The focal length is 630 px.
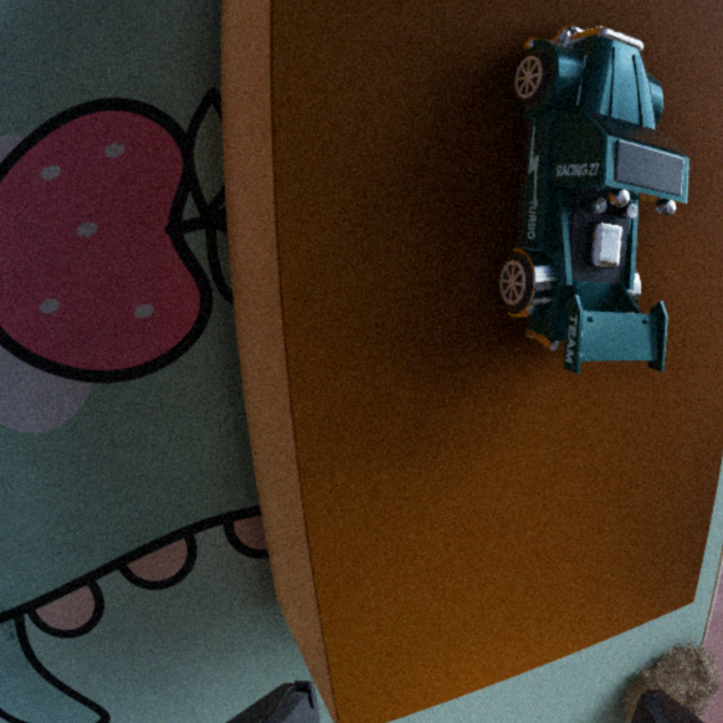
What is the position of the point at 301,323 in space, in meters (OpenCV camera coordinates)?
(-0.011, -0.007, 0.116)

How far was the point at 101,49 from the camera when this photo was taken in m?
0.152

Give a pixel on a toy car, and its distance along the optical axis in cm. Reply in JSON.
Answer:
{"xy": [608, 92], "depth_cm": 10.6}

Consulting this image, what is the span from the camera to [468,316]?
127 millimetres

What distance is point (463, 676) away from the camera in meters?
0.149

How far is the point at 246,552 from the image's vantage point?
7.75 inches

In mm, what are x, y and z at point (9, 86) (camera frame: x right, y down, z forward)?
(-96, -79, 146)

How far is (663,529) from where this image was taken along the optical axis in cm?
16.3

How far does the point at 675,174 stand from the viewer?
0.105 m

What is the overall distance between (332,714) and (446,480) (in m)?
0.070

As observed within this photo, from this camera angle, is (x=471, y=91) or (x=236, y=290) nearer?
(x=471, y=91)

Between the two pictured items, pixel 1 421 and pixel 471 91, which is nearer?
pixel 471 91

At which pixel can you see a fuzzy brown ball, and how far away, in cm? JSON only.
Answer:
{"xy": [692, 678], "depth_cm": 27.4}

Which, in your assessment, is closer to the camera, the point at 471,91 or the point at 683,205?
the point at 471,91

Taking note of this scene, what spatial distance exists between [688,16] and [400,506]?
139mm

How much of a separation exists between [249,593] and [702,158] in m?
0.189

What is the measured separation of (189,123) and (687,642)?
34.9 centimetres

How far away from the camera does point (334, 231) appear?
11.5 cm

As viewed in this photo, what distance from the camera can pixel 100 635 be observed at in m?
0.183
